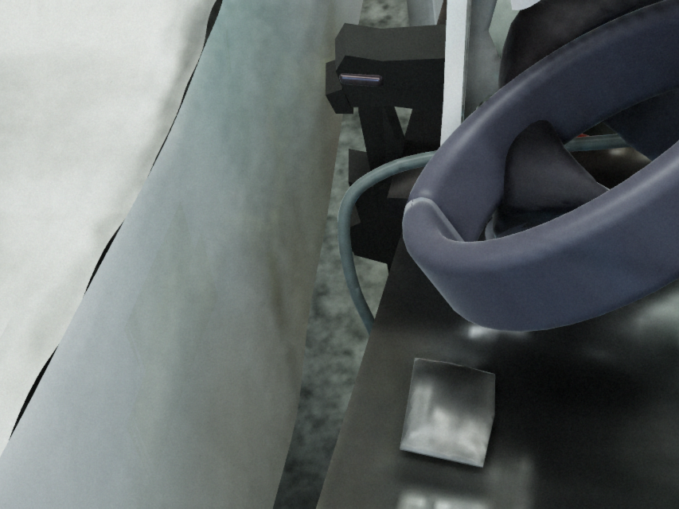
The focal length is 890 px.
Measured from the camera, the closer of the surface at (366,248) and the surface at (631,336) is the surface at (631,336).
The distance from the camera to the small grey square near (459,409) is thirteen inches.
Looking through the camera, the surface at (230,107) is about seventeen inches away.
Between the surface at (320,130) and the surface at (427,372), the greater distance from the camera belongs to the surface at (320,130).
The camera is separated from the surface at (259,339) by twenty inches.
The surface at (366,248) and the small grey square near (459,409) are seven inches apart.
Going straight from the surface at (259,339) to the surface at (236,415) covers two inches.
